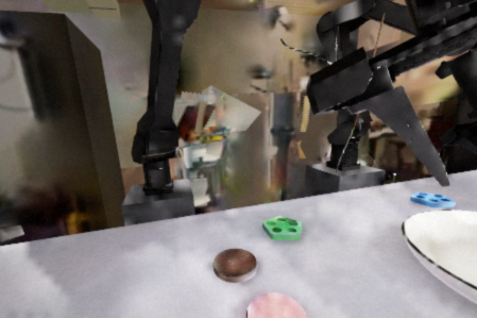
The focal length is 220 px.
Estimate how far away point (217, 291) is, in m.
0.20
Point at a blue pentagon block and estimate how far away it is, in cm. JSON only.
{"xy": [432, 200], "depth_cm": 34.8}
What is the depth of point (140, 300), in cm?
19.1
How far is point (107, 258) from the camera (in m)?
0.25
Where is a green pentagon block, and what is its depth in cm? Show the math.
Location: (279, 227)
Opposite edges: (262, 228), (301, 228)
Span in the image = 301 − 262 = 39 px
Physical span ≈ 5.0 cm
Distance from the camera = focal length × physical span ÷ span in the image = 220 × 5.0 ÷ 39 = 28.2 cm
